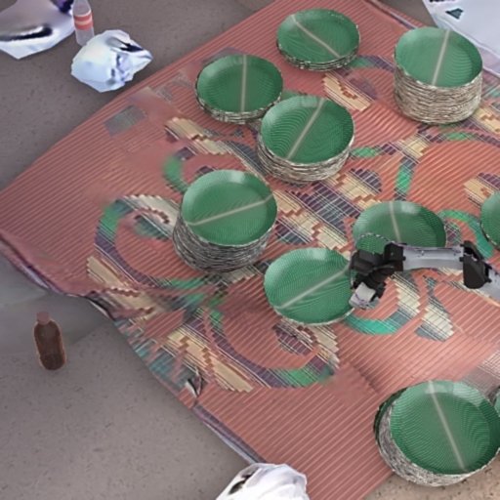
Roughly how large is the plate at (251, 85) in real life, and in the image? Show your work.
Physical size ≈ 31.8 cm
Opposite edges: (197, 84), (282, 84)
Size in pixels = 282 − 197 = 85 px
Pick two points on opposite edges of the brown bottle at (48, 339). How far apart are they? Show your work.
Physical size ≈ 8.1 cm
Opposite edges: (35, 343), (61, 337)
Size in pixels = √((61 − 35)² + (343 − 337)²) = 27 px
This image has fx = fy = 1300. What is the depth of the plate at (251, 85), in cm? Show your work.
Distance = focal length × physical size ÷ size in pixels = 1300 × 31.8 ÷ 85 = 486.4 cm
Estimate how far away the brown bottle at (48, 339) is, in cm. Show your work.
Distance = focal length × physical size ÷ size in pixels = 1300 × 8.1 ÷ 27 = 390.0 cm
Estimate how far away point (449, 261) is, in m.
3.884
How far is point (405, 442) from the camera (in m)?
3.671
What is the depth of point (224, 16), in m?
5.180
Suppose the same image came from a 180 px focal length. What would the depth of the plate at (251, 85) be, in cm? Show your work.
Distance = focal length × physical size ÷ size in pixels = 180 × 31.8 ÷ 85 = 67.3 cm
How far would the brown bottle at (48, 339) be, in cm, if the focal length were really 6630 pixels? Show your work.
Distance = focal length × physical size ÷ size in pixels = 6630 × 8.1 ÷ 27 = 1989.0 cm
